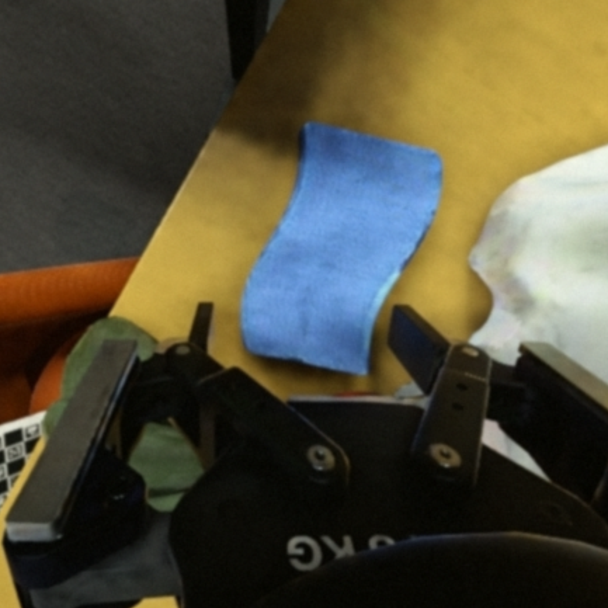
Along the camera's viewing axis, the blue sponge at 334,309 is 165 mm out.
A straight line from the spot at 506,82 to the blue sponge at 334,309 would be 137 mm long.
The spot at 494,465 is at a depth of 89 mm.
The spot at 410,204 has a depth from the camera of 159 mm.
Behind the spot at 506,82, at a greater camera distance, sits the spot at 48,149, by 576 mm.
In this photo, of the spot at 202,410 and the spot at 52,91, the more distant one is the spot at 52,91.
